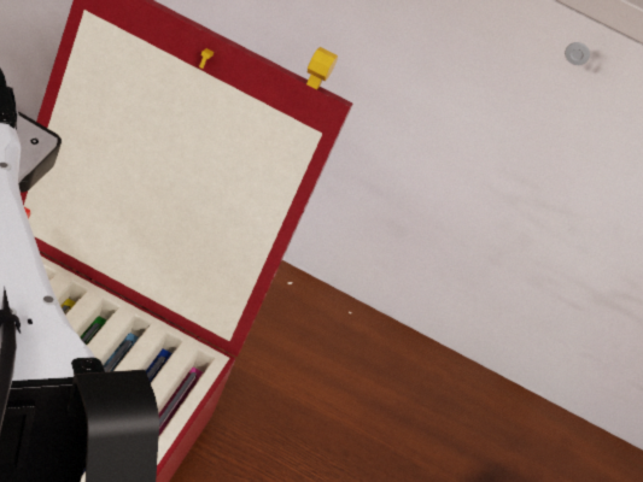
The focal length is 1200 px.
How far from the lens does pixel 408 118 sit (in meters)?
1.006

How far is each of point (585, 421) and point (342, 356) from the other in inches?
9.46

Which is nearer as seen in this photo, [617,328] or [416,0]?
[416,0]

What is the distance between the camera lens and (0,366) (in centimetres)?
41.8

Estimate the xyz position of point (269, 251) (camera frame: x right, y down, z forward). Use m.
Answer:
(-0.038, 0.008, 0.880)

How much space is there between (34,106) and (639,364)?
2.007 feet

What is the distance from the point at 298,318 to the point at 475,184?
0.676 ft

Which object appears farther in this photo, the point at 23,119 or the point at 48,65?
the point at 48,65

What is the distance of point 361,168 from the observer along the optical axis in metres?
1.051

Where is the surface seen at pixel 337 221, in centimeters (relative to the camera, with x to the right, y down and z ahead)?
(1.4, -1.8, 109.3)

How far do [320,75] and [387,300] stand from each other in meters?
0.363

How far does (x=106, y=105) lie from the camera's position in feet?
2.854

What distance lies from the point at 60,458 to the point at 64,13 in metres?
0.694

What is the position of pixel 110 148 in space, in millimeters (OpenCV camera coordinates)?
(-156, -68, 884)

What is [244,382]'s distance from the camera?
1.015 metres

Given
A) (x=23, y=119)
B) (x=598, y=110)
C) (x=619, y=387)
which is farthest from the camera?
(x=619, y=387)

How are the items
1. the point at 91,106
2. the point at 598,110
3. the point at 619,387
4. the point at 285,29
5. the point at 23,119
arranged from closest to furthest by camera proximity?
1. the point at 23,119
2. the point at 91,106
3. the point at 598,110
4. the point at 285,29
5. the point at 619,387

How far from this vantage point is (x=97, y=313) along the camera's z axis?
0.930m

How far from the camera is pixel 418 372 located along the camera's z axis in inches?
42.91

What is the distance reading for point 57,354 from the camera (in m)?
0.440

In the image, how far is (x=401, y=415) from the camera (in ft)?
3.430

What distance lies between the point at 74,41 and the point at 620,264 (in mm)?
484

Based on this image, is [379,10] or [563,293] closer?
[379,10]
